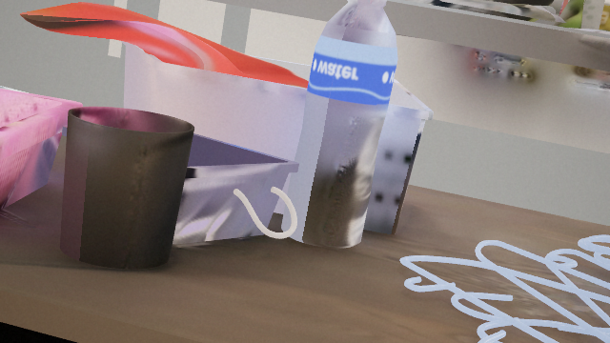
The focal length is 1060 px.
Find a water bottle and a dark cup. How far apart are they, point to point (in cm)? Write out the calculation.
Water bottle: at (362, 83), depth ≈ 83.3 cm
Dark cup: at (106, 213), depth ≈ 71.3 cm
Difference across the image ≈ 20.4 cm
Depth difference = 83.3 - 71.3 = 12.0 cm
Straight-line distance = √(difference across the image² + depth difference²) = √(20.4² + 12.0²) = 23.7 cm
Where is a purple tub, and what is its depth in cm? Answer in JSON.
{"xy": [239, 180], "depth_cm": 82.4}
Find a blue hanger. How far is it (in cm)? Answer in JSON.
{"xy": [595, 246], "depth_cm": 87.7}
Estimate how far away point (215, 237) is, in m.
0.831
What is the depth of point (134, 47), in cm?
105.0
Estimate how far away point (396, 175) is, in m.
0.924
